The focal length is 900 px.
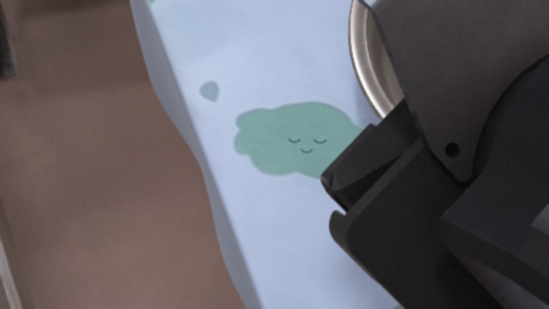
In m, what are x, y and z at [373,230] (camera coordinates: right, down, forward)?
(0.021, 0.016, 0.196)

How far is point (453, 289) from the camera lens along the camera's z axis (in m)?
0.203

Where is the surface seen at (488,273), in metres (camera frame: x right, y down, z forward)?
(0.038, 0.021, 0.162)

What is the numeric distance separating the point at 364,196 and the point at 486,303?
3.8 cm

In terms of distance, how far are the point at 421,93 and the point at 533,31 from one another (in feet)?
0.094

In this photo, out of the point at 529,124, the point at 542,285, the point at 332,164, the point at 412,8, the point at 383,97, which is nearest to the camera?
the point at 542,285

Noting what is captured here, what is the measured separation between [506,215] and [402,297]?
4.8 centimetres

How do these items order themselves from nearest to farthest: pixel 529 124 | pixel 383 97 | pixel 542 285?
1. pixel 542 285
2. pixel 529 124
3. pixel 383 97

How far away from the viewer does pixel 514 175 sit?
0.544 ft

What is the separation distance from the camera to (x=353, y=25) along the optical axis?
433 millimetres

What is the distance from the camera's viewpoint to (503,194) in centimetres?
16.5

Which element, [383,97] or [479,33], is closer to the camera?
[479,33]

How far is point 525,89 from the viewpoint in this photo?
0.174m

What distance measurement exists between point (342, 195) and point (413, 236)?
23mm

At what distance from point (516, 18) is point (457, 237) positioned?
54mm

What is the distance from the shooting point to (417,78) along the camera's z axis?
0.622 feet

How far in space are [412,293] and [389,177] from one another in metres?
0.027

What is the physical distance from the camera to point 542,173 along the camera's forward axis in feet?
0.518

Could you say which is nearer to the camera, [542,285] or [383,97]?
[542,285]

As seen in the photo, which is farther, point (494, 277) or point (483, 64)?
point (483, 64)

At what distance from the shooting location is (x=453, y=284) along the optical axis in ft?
0.664

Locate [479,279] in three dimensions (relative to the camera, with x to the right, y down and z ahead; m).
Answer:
(0.040, 0.025, 0.178)

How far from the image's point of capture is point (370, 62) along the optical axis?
0.423 meters
